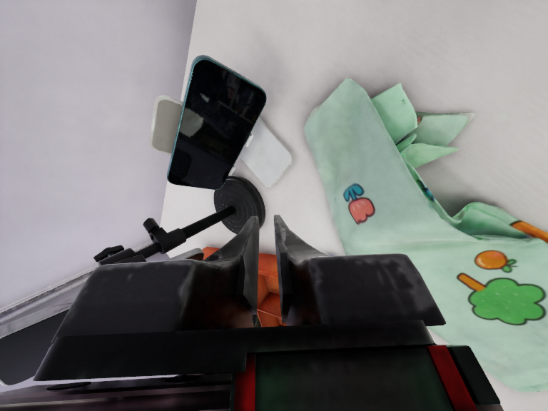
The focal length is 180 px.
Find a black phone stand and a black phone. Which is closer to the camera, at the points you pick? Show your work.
Black phone stand: pixel (240, 207), depth ~ 30.2 cm
Black phone: pixel (228, 106), depth ~ 17.5 cm
Depths: 17.5 < 30.2
Closer to the camera: black phone
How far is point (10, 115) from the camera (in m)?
0.220
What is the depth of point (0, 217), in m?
0.287
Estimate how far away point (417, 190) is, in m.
0.128
